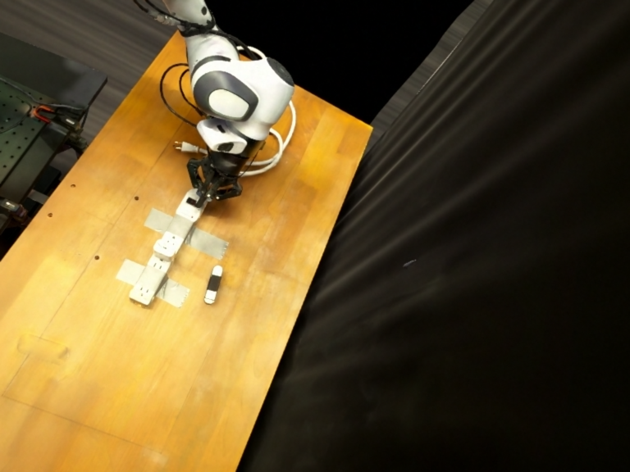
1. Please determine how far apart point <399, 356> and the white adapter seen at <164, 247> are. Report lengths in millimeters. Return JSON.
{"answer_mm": 571}
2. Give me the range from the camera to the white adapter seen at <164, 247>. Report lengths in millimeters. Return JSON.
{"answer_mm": 948}
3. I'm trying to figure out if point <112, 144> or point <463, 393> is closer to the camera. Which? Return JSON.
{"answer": "point <463, 393>"}
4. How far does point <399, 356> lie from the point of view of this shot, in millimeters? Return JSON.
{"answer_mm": 584}
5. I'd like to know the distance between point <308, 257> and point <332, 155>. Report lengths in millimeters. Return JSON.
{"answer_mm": 309}
